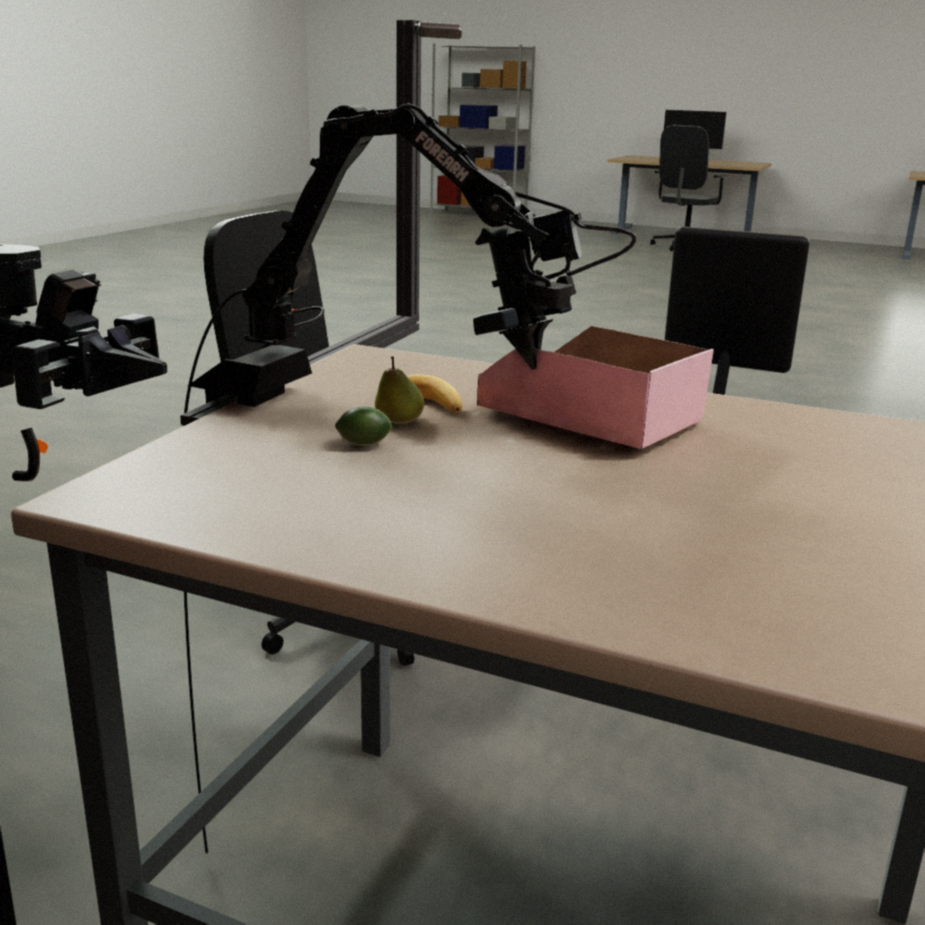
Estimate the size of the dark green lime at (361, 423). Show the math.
True size: about 6.5 cm
Endpoints: (347, 410), (379, 441)
Size in the image = sqrt((379 - 347)^2 + (441 - 410)^2) = 45 px
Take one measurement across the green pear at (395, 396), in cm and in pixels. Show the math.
True size: about 8.3 cm
Endpoints: (381, 378), (413, 420)
Size in the image = sqrt((413 - 381)^2 + (420 - 378)^2) = 53 px
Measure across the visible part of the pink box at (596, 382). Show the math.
True size: about 34.1 cm
Endpoints: (494, 363), (705, 404)
Size in the image = sqrt((705 - 494)^2 + (404 - 363)^2) = 215 px
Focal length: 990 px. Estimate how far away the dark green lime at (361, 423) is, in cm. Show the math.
Depth = focal length * true size / size in the image = 990 * 6.5 / 45 = 143.0 cm
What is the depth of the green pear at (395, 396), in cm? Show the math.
Depth = focal length * true size / size in the image = 990 * 8.3 / 53 = 155.0 cm
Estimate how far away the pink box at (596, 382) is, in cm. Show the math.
Depth = focal length * true size / size in the image = 990 * 34.1 / 215 = 157.0 cm
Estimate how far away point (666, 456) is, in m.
1.454
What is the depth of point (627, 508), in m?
1.275
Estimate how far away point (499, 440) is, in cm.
150.2
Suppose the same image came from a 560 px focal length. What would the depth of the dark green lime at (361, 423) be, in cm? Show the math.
Depth = focal length * true size / size in the image = 560 * 6.5 / 45 = 80.9 cm
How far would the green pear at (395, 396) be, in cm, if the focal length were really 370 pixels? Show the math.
Depth = focal length * true size / size in the image = 370 * 8.3 / 53 = 57.9 cm
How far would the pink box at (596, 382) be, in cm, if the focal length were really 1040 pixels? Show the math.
Depth = focal length * true size / size in the image = 1040 * 34.1 / 215 = 164.9 cm
